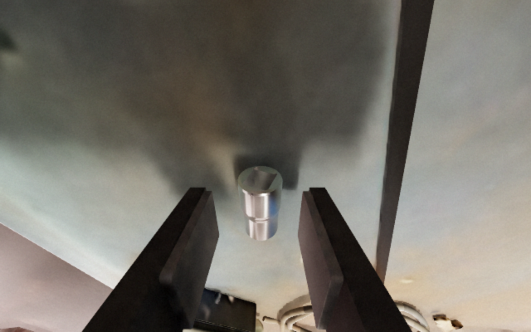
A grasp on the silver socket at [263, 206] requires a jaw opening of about 20 mm.
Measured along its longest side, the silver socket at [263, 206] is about 42 mm.
